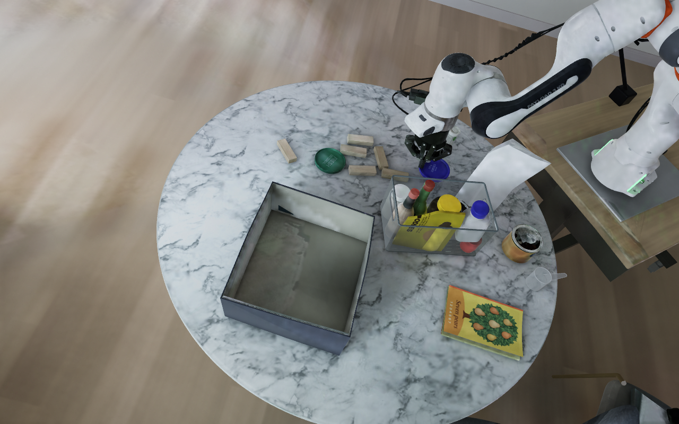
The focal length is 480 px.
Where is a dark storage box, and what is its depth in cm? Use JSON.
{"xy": [295, 280], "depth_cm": 112.0}
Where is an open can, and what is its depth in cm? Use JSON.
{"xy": [522, 255], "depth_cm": 124.2}
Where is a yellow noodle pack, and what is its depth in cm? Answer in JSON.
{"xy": [435, 220], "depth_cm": 111.7}
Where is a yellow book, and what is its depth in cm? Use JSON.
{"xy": [505, 336], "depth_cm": 112.9}
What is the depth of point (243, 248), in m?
1.024
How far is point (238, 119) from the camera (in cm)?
137.3
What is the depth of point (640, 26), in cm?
94.1
